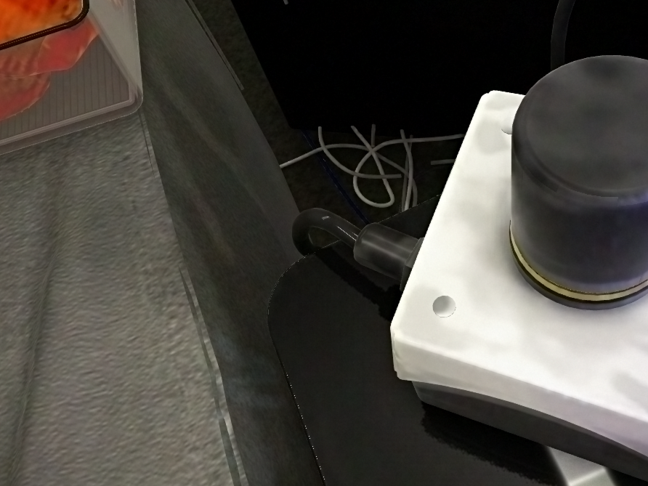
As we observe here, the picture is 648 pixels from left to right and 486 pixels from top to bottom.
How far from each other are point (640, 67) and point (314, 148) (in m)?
1.05

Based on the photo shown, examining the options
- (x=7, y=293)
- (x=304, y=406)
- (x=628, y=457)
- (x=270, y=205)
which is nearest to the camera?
(x=628, y=457)

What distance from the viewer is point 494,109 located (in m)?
0.18

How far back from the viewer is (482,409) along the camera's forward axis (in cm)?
18.7

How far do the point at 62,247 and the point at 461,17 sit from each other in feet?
2.32

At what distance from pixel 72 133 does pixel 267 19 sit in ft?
2.31

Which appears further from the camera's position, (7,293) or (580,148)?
(7,293)

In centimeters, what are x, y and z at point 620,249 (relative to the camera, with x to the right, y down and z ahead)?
(5.5, 0.1, 12.7)

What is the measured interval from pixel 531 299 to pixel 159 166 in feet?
0.58

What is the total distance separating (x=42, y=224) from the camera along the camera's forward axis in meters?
0.28

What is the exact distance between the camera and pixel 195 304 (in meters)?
0.25

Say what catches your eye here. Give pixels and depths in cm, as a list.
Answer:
- stop button box [554, 298]: 15.2 cm

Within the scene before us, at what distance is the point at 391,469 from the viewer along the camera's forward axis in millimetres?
208

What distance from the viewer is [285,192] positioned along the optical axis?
49.6cm

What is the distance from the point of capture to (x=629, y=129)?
0.12 metres

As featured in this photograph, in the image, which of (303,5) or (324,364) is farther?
(303,5)

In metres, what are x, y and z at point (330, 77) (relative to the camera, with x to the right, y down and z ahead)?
(0.009, -0.246, 1.036)

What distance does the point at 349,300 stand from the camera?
23.6 centimetres
